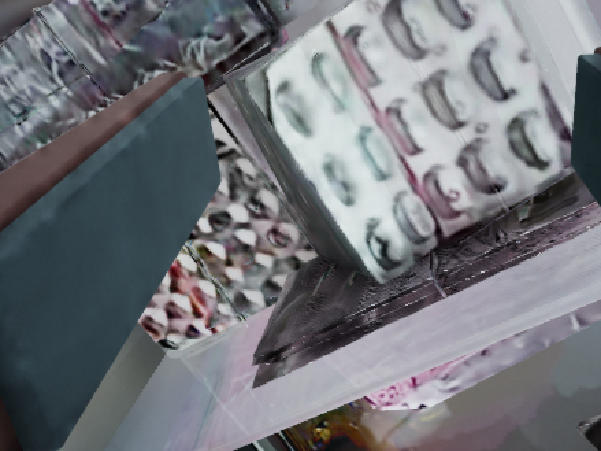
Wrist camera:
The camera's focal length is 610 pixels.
gap fingertips the spot at pixel x=503, y=147: 3.0 inches.
gripper-frame offset to the spot at pixel x=542, y=154: Right: 1.8 inches, down: 1.3 inches, forward: 2.4 inches.
